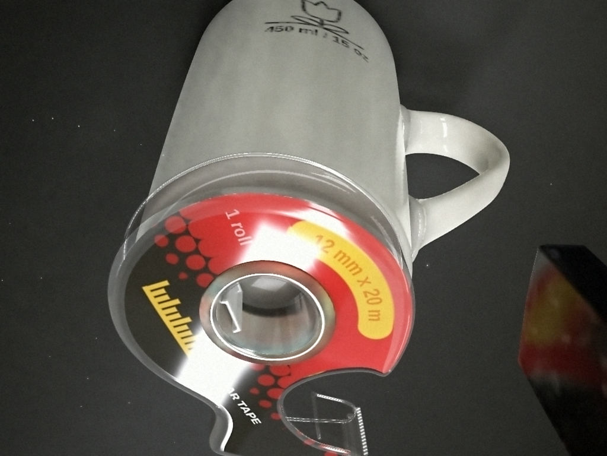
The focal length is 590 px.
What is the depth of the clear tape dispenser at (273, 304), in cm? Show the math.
True size ~ 6.7 cm
Edge pixels: (108, 304), (415, 304)
Size in pixels = 415 - 108 = 307 px
Depth = focal length * true size / size in pixels = 590 * 6.7 / 307 = 12.9 cm
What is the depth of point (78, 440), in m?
0.396
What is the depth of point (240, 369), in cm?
14.2
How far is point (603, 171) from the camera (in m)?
0.271
